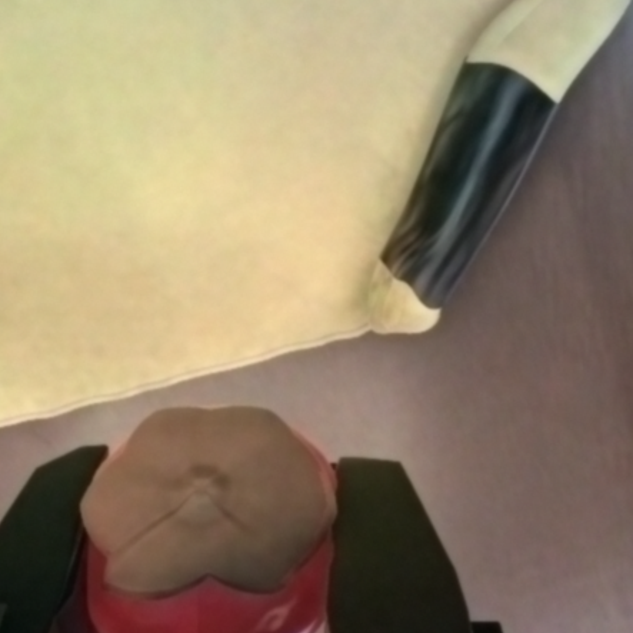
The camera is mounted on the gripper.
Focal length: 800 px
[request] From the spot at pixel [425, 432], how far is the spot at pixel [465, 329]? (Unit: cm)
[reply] 3.3 centimeters
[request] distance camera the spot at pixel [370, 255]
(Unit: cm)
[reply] 17.7 centimeters
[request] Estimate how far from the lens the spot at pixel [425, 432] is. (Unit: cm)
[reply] 21.0 centimeters
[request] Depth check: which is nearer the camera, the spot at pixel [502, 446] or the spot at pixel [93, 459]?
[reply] the spot at pixel [93, 459]
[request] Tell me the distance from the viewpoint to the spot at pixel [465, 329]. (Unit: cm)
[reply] 19.3 centimeters
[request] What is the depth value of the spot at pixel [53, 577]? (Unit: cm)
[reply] 10.4 centimeters
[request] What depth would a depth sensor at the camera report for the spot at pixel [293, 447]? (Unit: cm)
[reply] 11.7 centimeters
